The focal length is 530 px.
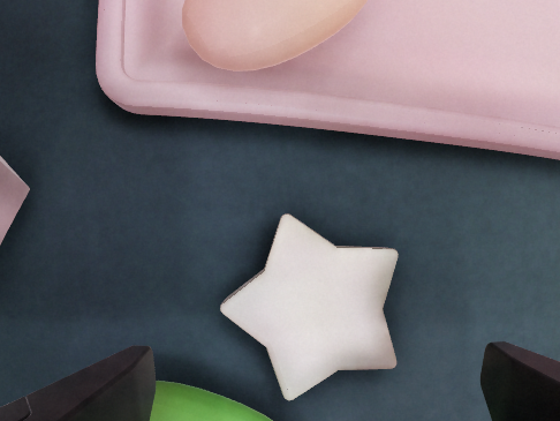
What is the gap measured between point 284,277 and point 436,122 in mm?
63

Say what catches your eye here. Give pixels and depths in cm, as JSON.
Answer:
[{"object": "peach egg", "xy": [278, 20], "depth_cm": 12.6}, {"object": "white star", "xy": [328, 290], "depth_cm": 14.6}]

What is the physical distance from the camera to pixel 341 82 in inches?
6.04

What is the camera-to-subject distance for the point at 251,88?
0.15 metres

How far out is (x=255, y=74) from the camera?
154 millimetres

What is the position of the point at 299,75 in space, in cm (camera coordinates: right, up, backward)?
(0.6, 4.0, -15.4)

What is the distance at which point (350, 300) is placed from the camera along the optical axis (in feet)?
0.48

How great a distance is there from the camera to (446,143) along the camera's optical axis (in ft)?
0.52

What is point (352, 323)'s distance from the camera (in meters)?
0.14

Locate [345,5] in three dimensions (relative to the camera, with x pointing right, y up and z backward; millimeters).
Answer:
(17, 54, -131)

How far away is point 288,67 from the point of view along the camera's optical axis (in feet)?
0.50

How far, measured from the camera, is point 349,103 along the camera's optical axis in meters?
0.15

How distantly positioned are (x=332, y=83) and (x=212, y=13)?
44mm
